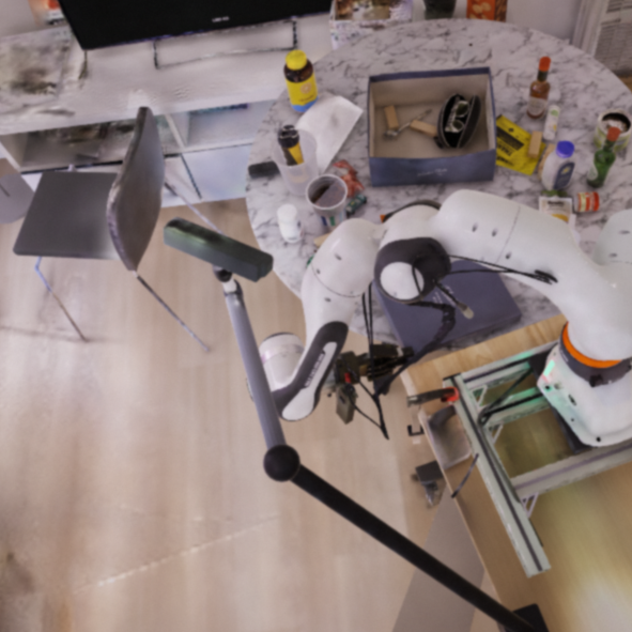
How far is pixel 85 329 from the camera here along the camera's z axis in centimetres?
256.3

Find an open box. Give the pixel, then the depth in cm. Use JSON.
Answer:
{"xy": [391, 154], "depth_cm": 179.3}

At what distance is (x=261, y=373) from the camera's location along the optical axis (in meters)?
1.00

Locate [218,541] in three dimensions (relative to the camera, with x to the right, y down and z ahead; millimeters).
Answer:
(-303, 702, 2137)

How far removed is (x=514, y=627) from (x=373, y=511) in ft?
3.24

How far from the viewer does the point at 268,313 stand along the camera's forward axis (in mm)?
2488

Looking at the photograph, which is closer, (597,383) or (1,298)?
(597,383)

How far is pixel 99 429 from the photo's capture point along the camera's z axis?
2368mm

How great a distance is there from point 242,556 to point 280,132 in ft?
4.19

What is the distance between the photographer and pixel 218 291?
2561mm

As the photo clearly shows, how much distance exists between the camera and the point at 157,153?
2.10 metres

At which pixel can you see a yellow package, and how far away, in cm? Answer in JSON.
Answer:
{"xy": [506, 133], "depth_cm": 177.1}

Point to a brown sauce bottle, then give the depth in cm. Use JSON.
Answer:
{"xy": [542, 92], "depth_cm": 170.1}

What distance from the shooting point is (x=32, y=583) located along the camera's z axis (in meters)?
2.16

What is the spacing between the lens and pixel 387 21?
2044 millimetres

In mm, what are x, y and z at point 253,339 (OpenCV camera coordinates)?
(-94, 36, 1043)

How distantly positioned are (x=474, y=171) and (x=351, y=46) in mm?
609

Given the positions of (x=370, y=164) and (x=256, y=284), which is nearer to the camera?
(x=370, y=164)

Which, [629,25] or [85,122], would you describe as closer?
[85,122]

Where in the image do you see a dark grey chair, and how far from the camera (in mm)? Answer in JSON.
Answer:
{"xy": [101, 221], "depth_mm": 2164}

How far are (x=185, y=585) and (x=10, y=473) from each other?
744mm
